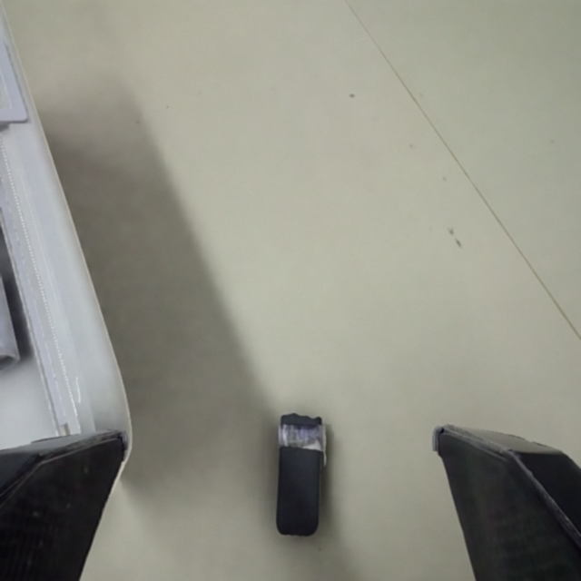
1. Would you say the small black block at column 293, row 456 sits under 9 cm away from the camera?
No.
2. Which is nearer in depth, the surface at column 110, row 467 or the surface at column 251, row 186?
The surface at column 110, row 467.
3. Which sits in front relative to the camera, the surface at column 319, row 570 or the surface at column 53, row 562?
The surface at column 53, row 562.
